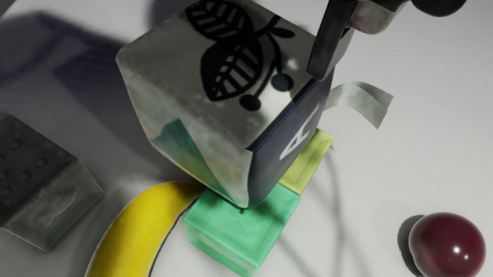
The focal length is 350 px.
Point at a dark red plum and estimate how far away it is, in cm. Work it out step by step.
Location: (439, 252)
Endpoints: (414, 261), (482, 235)
Apparent span = √((482 − 414)² + (261 − 235)²) = 73 px
True span ≈ 5.0 cm
Distance = focal length × true span / apparent span = 350 × 5.0 / 73 = 24.0 cm
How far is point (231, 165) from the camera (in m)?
0.159
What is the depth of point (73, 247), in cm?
23.9
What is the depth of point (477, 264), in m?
0.237
